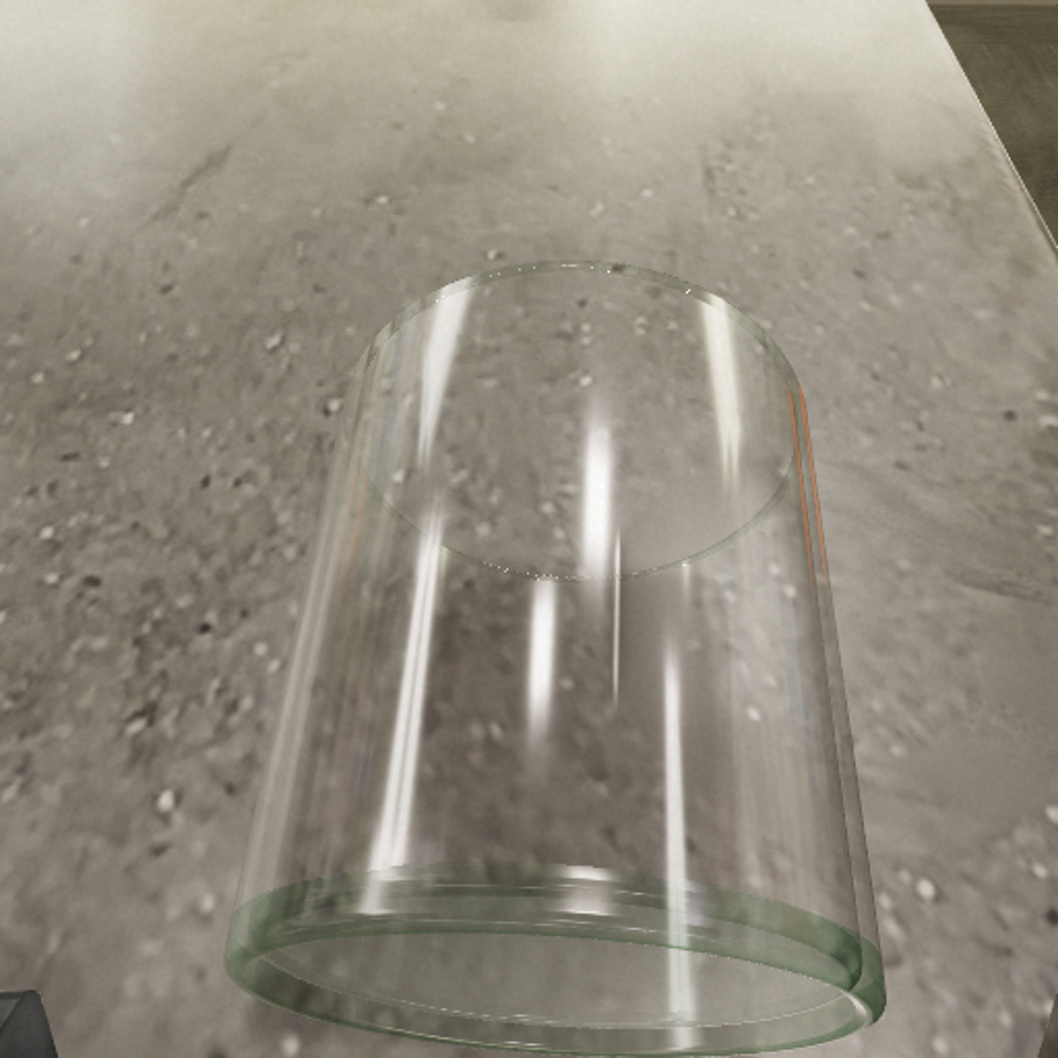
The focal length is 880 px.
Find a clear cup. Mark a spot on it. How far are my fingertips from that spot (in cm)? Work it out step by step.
Where the fingertips would meet: pixel (542, 937), depth ≈ 8.9 cm
Clear cup: pixel (620, 612), depth ≈ 9.2 cm
Ahead = object depth - fingertip depth = 9.2 - 8.9 = 0.3 cm
Right of the fingertips ≈ 0.8 cm
Down from the fingertips ≈ -3.3 cm
Total distance = sqrt(ahead^2 + right^2 + down^2) = sqrt(0.3^2 + 0.8^2 + (-3.3)^2) = 3.4 cm
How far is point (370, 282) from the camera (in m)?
0.26
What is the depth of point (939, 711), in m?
0.17
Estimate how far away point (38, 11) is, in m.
0.40
